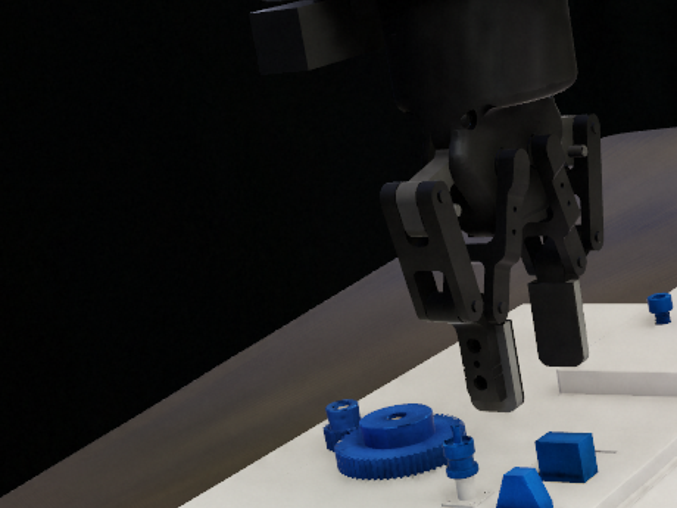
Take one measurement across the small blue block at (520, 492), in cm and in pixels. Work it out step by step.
Physical size ≈ 2.0 cm
Endpoints: (499, 492), (548, 492)
Size in the image = 548 - 499 = 49 px
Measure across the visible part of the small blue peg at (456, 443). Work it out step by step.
Physical size ≈ 2.3 cm
Endpoints: (453, 424), (464, 478)
Size in the image = √((464 - 453)² + (478 - 424)²) = 55 px
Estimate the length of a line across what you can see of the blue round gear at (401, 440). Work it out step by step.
Physical size ≈ 6.0 cm
Endpoints: (335, 454), (465, 428)
Size in the image = √((465 - 335)² + (454 - 428)²) = 133 px
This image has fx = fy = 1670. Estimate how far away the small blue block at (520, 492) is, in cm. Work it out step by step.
Depth = focal length × physical size / size in the image = 1670 × 2.0 / 49 = 68.2 cm
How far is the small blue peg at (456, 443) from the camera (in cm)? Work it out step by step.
Depth = focal length × physical size / size in the image = 1670 × 2.3 / 55 = 69.8 cm
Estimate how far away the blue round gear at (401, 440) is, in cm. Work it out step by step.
Depth = focal length × physical size / size in the image = 1670 × 6.0 / 133 = 75.3 cm
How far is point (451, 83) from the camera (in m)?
0.641
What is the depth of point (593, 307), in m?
0.979
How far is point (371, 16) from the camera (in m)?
0.700
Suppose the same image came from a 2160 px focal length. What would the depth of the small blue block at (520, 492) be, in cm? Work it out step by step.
Depth = focal length × physical size / size in the image = 2160 × 2.0 / 49 = 88.2 cm
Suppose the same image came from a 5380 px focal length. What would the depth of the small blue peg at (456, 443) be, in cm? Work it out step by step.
Depth = focal length × physical size / size in the image = 5380 × 2.3 / 55 = 225.0 cm
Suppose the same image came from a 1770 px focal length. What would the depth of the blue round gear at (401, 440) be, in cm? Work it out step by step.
Depth = focal length × physical size / size in the image = 1770 × 6.0 / 133 = 79.8 cm
